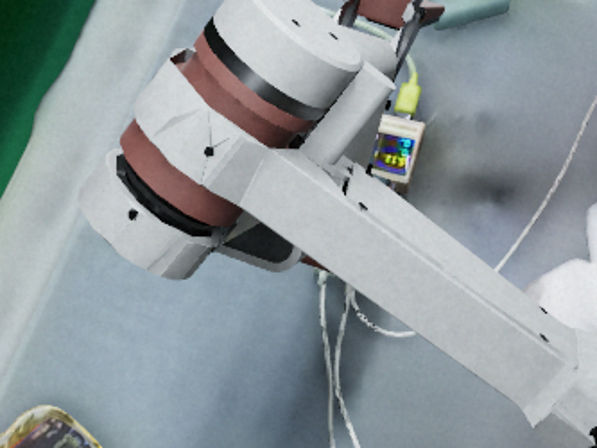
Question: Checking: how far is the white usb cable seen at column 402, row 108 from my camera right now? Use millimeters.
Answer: 1119 millimeters

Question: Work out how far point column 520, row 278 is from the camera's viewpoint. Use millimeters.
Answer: 1079 millimeters

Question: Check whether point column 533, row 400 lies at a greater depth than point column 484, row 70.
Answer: No

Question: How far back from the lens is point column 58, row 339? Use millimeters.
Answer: 1070 millimeters

